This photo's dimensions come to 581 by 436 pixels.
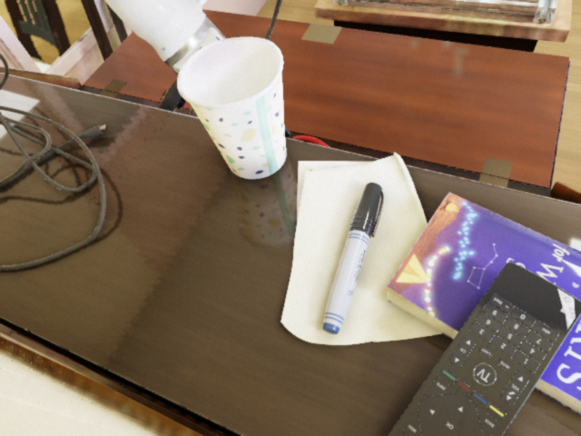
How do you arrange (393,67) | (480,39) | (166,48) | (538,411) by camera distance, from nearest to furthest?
1. (538,411)
2. (166,48)
3. (393,67)
4. (480,39)

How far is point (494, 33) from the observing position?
1035 millimetres

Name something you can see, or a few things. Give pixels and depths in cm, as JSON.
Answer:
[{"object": "marker pen", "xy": [345, 283], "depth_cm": 33.3}, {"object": "white patterned paper cup", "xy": [241, 121], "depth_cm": 35.0}, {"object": "cable", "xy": [88, 134], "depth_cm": 48.2}, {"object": "chair", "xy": [103, 49], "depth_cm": 142.2}, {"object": "wooden panel", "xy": [344, 80], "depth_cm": 87.1}]

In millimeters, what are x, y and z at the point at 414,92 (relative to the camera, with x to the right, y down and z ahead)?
(236, -239, 826)

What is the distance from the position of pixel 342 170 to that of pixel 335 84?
1.668 feet

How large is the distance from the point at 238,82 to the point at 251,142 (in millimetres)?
73

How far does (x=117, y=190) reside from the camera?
44.5 centimetres

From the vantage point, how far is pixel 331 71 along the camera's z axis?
891mm

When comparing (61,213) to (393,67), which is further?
(393,67)

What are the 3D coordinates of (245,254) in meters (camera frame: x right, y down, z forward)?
(-0.040, 0.032, 0.383)

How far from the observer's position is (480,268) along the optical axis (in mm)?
316

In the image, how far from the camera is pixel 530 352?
26.0 cm

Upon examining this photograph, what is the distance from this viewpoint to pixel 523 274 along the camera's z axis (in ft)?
0.905

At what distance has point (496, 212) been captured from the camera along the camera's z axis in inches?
14.68

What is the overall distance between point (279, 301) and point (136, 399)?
1212 mm

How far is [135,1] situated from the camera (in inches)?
21.32

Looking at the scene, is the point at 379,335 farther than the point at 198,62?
No

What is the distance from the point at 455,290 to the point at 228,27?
0.914m
